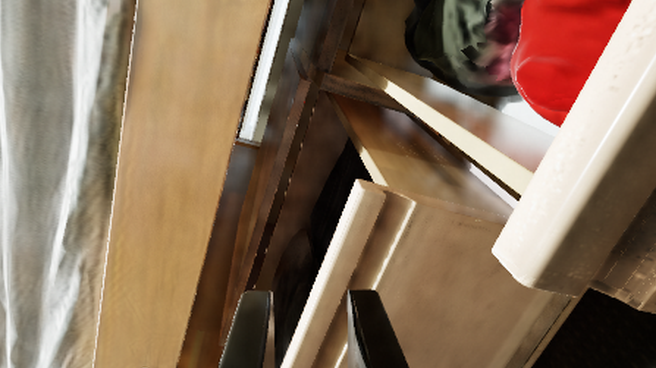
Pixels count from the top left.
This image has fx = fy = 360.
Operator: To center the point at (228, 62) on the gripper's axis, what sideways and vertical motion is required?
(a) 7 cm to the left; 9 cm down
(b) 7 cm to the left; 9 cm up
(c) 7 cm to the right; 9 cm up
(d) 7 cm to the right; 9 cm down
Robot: (b) 7 cm to the left; 9 cm up
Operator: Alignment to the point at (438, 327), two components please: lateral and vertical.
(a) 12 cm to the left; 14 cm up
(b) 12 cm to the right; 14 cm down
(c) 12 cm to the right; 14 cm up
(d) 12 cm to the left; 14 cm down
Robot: (b) 12 cm to the right; 14 cm down
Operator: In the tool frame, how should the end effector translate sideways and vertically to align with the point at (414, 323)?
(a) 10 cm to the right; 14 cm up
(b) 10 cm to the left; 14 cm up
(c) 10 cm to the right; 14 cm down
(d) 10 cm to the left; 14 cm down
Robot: (c) 10 cm to the right; 14 cm down
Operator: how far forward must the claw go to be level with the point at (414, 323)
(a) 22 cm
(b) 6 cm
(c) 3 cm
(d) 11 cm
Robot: (a) 22 cm
